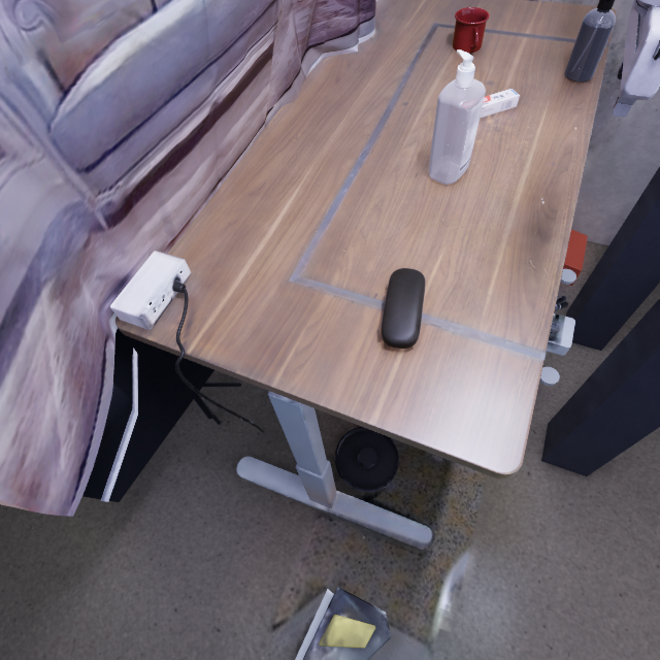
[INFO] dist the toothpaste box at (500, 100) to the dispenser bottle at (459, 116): 1.1ft
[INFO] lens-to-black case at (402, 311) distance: 2.5ft
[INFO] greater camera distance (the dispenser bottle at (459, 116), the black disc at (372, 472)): the black disc
